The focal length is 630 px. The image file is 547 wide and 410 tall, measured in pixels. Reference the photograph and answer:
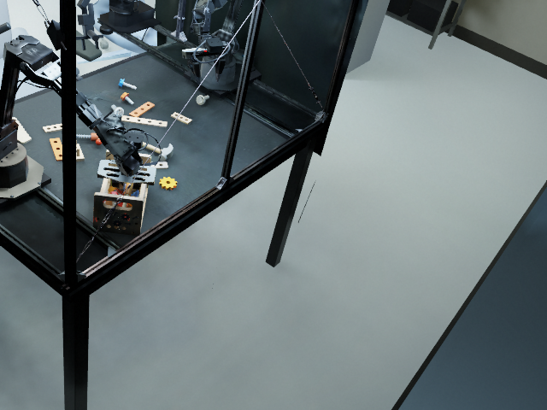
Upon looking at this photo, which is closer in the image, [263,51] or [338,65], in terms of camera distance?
[338,65]

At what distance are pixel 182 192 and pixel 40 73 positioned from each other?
1.910 ft

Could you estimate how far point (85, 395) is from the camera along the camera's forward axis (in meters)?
1.922

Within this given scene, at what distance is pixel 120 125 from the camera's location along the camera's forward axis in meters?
1.553

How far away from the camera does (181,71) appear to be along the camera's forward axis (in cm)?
244.9

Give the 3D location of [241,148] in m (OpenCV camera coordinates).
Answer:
(-0.110, -0.194, 2.145)

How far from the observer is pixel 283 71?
239.3 cm

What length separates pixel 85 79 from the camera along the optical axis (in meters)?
2.266

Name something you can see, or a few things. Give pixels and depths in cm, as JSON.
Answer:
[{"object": "long wooden strip", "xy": [136, 121], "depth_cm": 212.7}]

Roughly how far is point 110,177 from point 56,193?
23.6cm

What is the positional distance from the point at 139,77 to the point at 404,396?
1543mm

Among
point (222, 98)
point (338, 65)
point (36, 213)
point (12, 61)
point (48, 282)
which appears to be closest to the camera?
point (12, 61)

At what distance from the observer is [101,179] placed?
1878 mm

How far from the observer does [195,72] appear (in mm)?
2062

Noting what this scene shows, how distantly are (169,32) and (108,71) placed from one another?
418 millimetres

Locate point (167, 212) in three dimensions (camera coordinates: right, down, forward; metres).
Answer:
(-0.310, 0.021, 1.830)

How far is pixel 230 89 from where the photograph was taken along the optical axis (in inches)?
92.86

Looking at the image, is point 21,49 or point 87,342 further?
point 87,342
